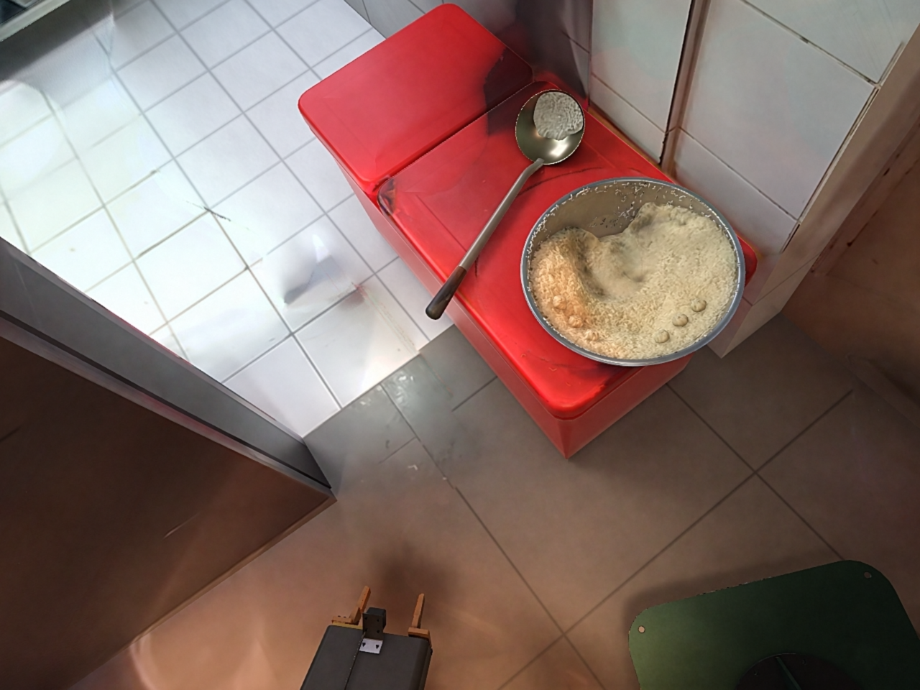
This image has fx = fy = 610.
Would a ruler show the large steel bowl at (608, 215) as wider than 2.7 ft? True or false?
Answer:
false
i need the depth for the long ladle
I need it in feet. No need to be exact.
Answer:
approximately 4 ft
